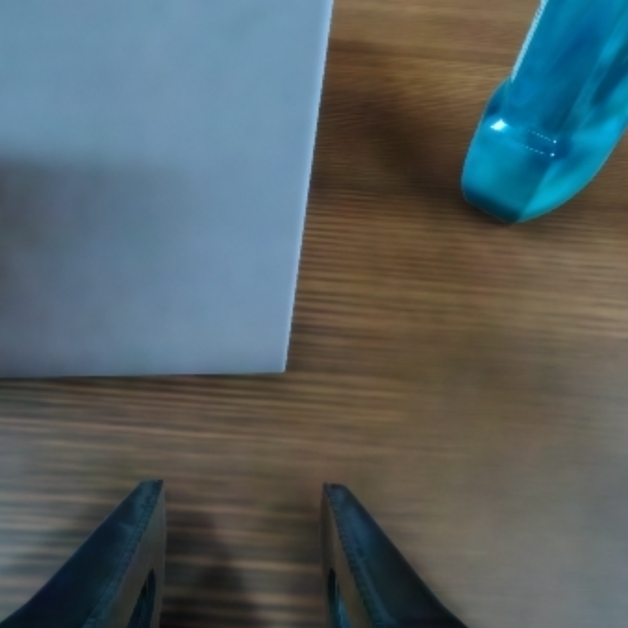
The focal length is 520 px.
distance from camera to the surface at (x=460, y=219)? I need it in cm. Measured from the camera, the surface at (x=460, y=219) is 16.1cm away.
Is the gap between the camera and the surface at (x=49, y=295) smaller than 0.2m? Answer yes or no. Yes.
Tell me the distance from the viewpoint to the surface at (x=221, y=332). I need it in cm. The distance from the camera to the surface at (x=221, y=332) is 10.4cm.
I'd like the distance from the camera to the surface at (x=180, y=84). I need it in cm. The z-distance from the camera to the surface at (x=180, y=84) is 6.1cm.
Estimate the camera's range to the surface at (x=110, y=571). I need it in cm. In this image, the depth of the surface at (x=110, y=571) is roughly 6.3cm.
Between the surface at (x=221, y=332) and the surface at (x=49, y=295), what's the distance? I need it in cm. The actual distance between the surface at (x=221, y=332) and the surface at (x=49, y=295) is close to 3.3cm.
